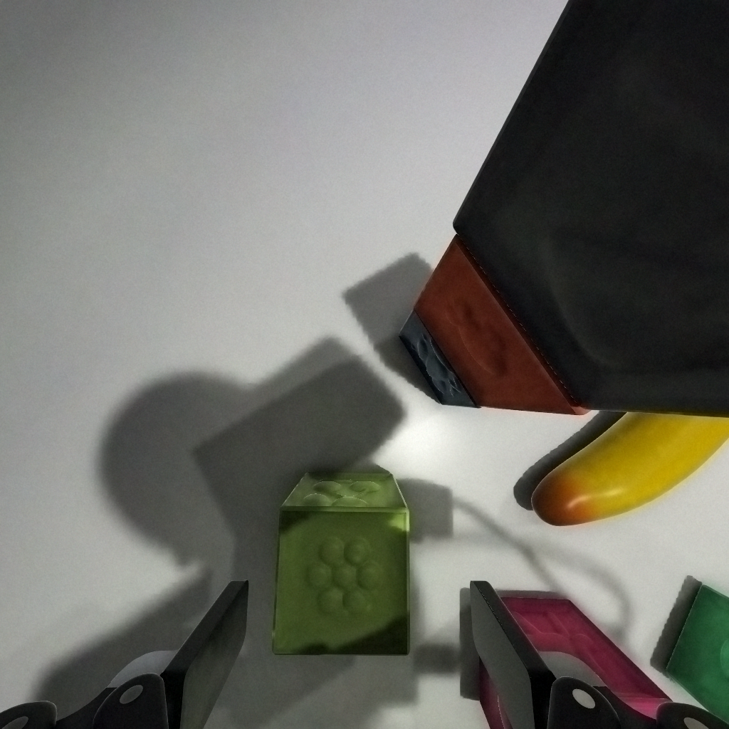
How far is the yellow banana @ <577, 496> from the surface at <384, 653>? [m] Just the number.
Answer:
0.115
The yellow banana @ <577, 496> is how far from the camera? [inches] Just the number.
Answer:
5.3
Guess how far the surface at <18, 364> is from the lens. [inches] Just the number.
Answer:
6.6
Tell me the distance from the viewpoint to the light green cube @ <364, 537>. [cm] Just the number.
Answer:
10.8
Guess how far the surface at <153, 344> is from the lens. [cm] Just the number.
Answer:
16.9
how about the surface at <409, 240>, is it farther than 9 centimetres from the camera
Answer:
yep
